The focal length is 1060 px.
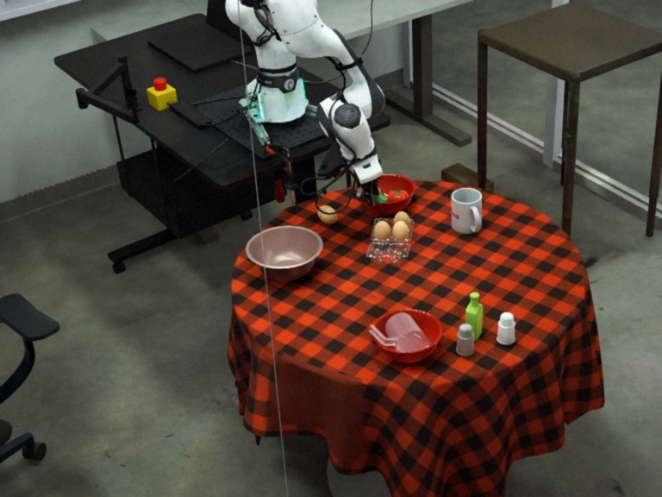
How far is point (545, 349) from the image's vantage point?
245.9 cm

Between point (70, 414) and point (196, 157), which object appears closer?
point (196, 157)

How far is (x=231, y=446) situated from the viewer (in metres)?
3.293

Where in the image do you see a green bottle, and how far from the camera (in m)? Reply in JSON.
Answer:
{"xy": [474, 307], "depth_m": 2.450}

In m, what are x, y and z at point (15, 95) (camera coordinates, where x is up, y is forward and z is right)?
(0.619, 4.280, -1.277)

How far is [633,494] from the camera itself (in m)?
3.031

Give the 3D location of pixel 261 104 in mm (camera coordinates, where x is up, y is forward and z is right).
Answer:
(419, 3091, -203)

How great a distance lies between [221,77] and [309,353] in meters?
1.348

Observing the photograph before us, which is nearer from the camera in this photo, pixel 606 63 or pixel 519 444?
pixel 519 444

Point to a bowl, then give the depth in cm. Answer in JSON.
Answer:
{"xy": [284, 248], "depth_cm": 282.8}

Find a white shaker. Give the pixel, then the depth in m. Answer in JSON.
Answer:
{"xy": [503, 322], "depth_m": 2.445}

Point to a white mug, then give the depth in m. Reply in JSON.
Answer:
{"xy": [469, 220], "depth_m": 2.847}

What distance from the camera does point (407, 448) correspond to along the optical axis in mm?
2409

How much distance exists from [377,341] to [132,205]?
2.364m

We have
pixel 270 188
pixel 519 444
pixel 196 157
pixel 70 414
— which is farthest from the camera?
pixel 270 188

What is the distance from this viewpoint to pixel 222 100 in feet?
10.954

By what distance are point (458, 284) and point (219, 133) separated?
0.933 meters

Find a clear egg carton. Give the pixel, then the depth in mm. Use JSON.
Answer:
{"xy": [382, 250], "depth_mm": 2760}

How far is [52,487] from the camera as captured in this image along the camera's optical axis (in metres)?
3.192

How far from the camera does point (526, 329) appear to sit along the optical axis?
2.517m

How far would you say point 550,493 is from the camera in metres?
3.053

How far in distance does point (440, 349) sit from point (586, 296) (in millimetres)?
477
